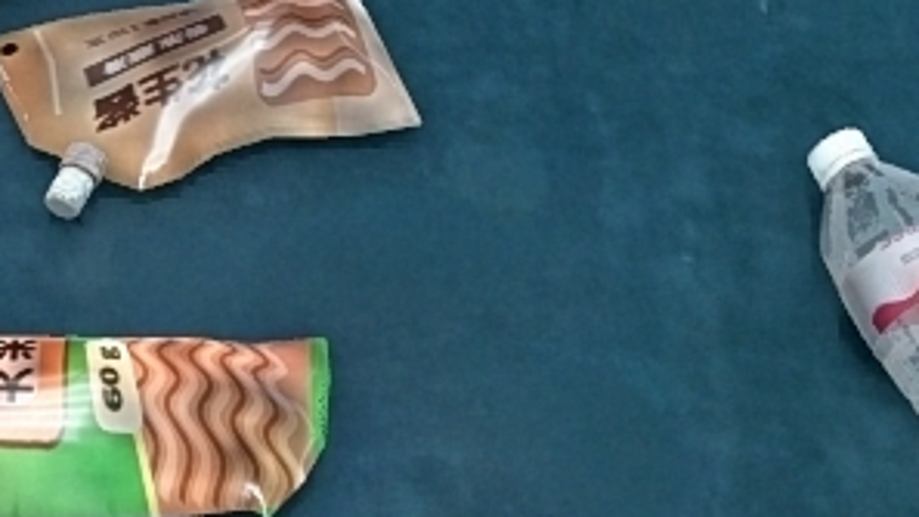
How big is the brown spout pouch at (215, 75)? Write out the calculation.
Physical size: about 17.6 cm
Endpoints: (19, 121), (379, 37)
Apparent size = sqrt((379 - 19)^2 + (121 - 37)^2) = 370 px
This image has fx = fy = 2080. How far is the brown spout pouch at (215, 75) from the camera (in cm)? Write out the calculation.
Distance from the camera = focal length * physical size / apparent size = 2080 * 17.6 / 370 = 98.9 cm
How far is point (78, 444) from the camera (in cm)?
85.7
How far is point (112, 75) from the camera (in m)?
0.97
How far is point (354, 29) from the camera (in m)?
1.01
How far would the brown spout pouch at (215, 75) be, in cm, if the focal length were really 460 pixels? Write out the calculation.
Distance from the camera = focal length * physical size / apparent size = 460 * 17.6 / 370 = 21.9 cm
